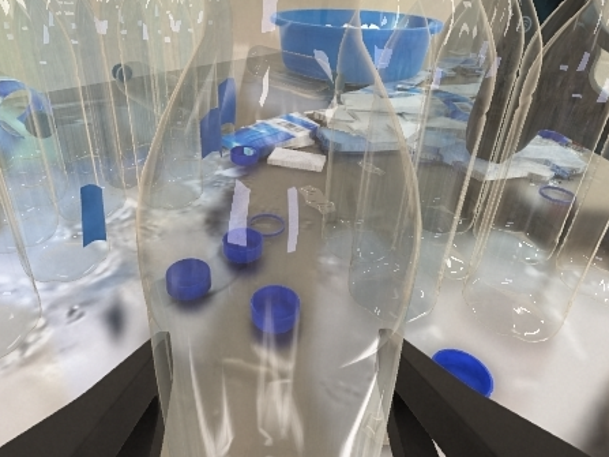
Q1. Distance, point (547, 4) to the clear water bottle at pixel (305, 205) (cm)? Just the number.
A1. 43.5

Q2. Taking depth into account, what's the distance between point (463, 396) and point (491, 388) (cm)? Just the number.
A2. 16.3

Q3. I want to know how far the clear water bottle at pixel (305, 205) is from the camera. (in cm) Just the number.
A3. 5.7

